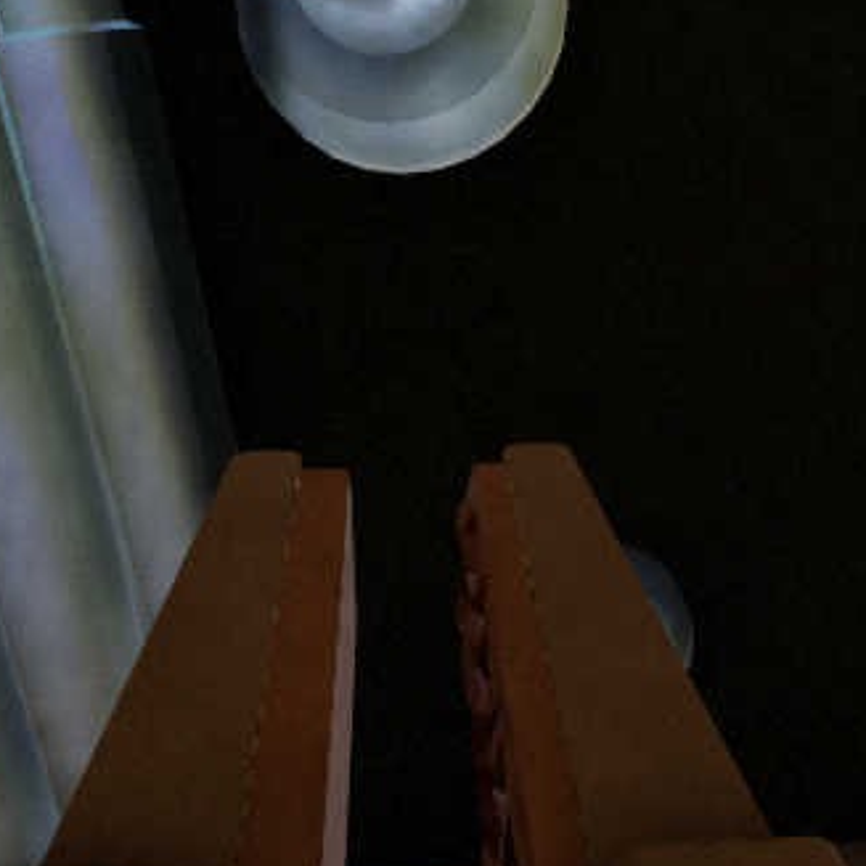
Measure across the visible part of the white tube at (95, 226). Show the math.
Real size ≈ 1.7 cm
Edges: (37, 242), (182, 203)
Apparent size = √((182 - 37)² + (242 - 203)²) = 150 px
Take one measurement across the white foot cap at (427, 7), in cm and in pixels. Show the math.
Real size ≈ 3.3 cm
Edges: (236, 7), (566, 7)
Apparent size = 566 - 236 = 330 px
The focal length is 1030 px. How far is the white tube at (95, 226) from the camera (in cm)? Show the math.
Distance from the camera = focal length × real size / apparent size = 1030 × 1.7 / 150 = 11.7 cm
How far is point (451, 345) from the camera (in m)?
0.143
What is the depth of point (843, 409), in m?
0.150
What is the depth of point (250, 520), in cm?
5.8
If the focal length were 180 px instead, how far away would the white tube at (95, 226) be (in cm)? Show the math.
Distance from the camera = focal length × real size / apparent size = 180 × 1.7 / 150 = 2.0 cm
